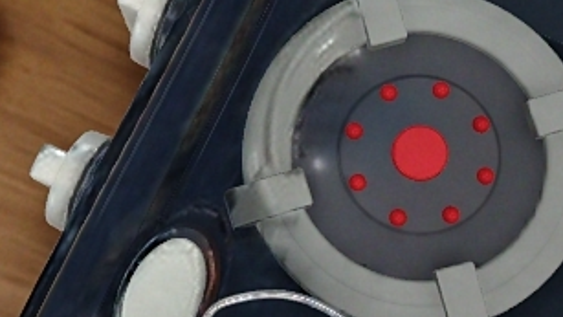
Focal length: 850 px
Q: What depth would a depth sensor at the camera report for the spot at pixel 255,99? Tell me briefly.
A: Depth: 198 millimeters.
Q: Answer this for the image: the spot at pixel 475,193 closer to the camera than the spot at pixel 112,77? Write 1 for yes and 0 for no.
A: 1
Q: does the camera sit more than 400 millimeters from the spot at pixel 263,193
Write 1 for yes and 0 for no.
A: 0
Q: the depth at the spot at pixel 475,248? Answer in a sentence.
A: The depth is 194 millimeters.
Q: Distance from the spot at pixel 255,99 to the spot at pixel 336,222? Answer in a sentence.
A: That's roughly 34 millimeters.
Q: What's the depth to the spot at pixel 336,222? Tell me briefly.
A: Depth: 194 millimeters.
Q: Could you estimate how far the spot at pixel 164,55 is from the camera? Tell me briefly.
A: Looks like 210 millimeters.
